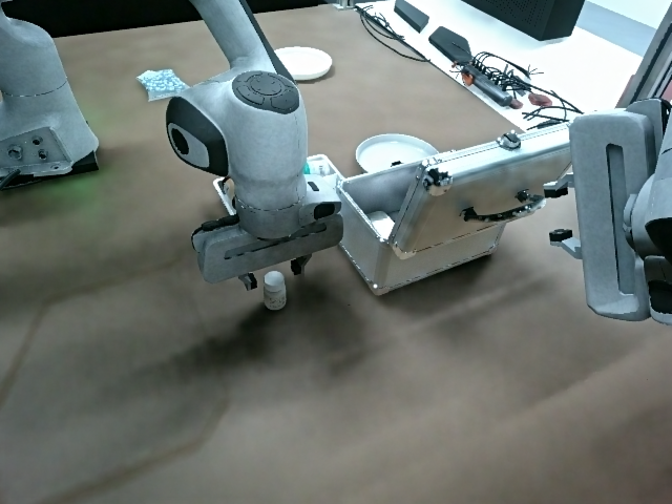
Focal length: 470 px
Query: Which object lies further away from the lens, the dark grey hub at 494,89 or the silver case at 431,231?
Result: The dark grey hub.
Query: Which object lies further away from the lens, the dark grey box at 442,40 or the small white bottle at 274,303?
Result: The dark grey box.
Query: Which object lies further away from the lens, pixel 593,248 or pixel 387,7?
Result: Pixel 387,7.
Query: Which object lies further away from the lens, pixel 40,384 or pixel 489,123?
Result: Pixel 489,123.
Query: Which object lies further away from the lens, pixel 284,385 or pixel 98,96?
Result: Pixel 98,96.
Query: Camera distance of pixel 668,50 in millimeters?
Result: 773 millimetres.
